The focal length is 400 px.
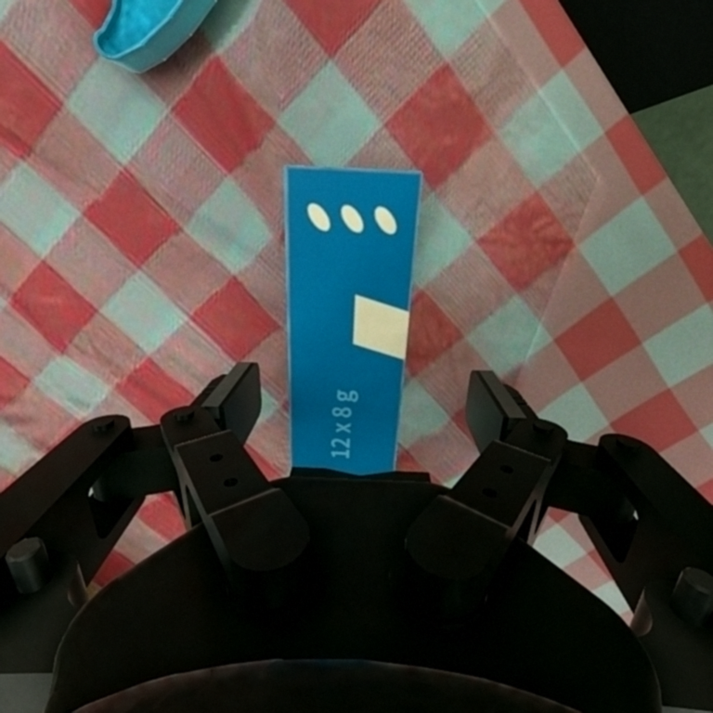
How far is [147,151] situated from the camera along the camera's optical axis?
0.552 feet

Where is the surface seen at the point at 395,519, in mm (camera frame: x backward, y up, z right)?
(-74, -31, 7)

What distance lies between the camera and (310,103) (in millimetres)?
161

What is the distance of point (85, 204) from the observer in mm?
176

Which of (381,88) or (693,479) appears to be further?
(693,479)

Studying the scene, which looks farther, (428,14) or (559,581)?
(428,14)

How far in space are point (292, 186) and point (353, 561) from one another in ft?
0.33

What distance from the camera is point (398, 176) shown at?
115mm

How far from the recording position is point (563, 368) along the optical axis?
19.8 centimetres

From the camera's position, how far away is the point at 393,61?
0.509ft

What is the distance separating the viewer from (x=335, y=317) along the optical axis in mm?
129

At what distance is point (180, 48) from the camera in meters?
0.15

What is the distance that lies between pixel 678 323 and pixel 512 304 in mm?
80

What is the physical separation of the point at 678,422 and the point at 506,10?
0.21 m

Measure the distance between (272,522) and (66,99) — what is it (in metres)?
0.20

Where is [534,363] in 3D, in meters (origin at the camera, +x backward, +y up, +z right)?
(-0.198, -0.003, 0.089)

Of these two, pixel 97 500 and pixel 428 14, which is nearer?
pixel 97 500

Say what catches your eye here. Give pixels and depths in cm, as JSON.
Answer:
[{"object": "blue box", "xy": [343, 217], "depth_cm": 11.9}]
